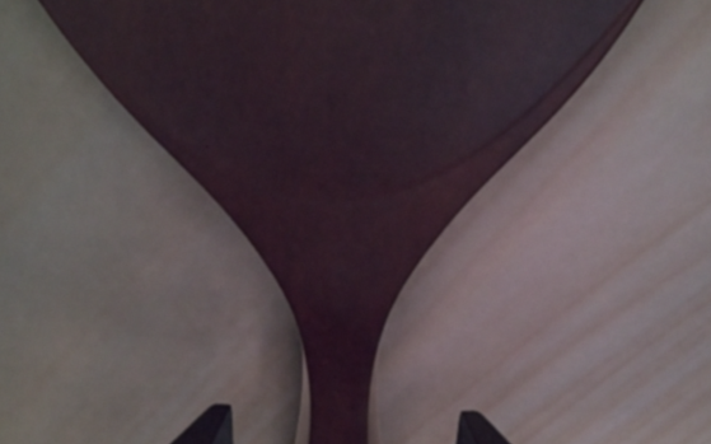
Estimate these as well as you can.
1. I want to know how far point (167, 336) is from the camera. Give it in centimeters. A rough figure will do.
Roughly 12 cm.
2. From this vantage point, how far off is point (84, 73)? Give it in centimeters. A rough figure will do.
I'd say 9 cm.
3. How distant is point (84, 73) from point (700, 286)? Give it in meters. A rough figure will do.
~0.11 m
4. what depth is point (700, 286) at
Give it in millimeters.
Depth: 130 mm.
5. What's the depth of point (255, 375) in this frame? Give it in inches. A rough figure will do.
5 in from the camera.
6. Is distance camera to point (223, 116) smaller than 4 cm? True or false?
False.
